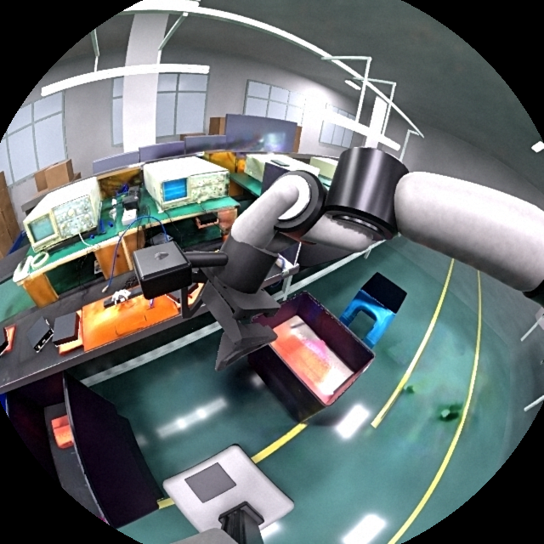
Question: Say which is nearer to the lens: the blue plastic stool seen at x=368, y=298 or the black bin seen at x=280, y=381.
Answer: The black bin

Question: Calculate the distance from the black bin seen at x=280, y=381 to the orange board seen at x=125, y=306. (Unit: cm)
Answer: 83.0 cm

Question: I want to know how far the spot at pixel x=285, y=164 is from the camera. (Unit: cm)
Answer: 106.8 cm

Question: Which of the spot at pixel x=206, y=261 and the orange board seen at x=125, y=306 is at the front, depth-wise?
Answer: The spot at pixel x=206, y=261

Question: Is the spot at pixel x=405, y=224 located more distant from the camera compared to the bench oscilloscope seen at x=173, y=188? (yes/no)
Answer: No

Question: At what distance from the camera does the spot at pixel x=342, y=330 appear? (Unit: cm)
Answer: 108.5 cm

